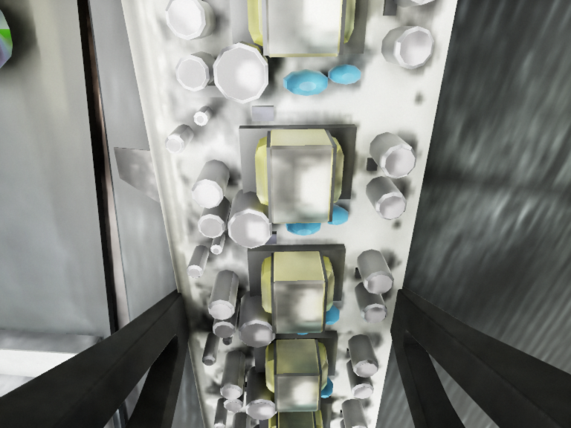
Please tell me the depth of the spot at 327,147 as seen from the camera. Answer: That's 0.069 metres.
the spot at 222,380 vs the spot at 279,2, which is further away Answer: The spot at 222,380 is further.
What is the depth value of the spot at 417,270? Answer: 0.110 metres.
